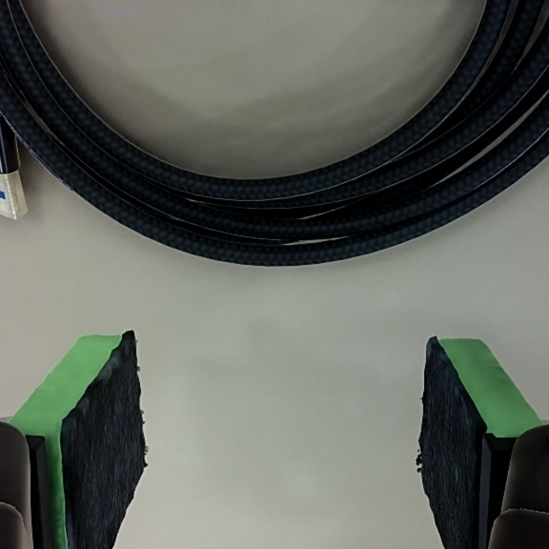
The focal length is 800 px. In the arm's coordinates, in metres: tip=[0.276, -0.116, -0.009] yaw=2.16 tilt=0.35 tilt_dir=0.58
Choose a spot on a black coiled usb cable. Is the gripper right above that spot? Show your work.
Black coiled usb cable: pixel (384, 215)
Spot straight below the gripper: (289, 235)
Offset right in the picture: about 0.020 m
Offset up in the picture: about 0.006 m
Picture right, in the arm's axes = (cos(yaw), sin(yaw)) = (cos(2.16), sin(2.16)) = (-0.556, 0.831)
Picture up, in the arm's axes = (-sin(yaw), cos(yaw)) = (-0.831, -0.556)
Move = offset right * picture right + offset up * picture up = 0.020 * (-0.556, 0.831) + 0.006 * (-0.831, -0.556) = (-0.016, 0.013) m
New position = tip + move = (0.276, -0.116) + (-0.016, 0.013) = (0.260, -0.103) m
Length of the move = sqrt((-0.016)^2 + 0.013^2) = 0.021 m
Lined up (within 0.02 m)? 0.021 >= 0.02, so no
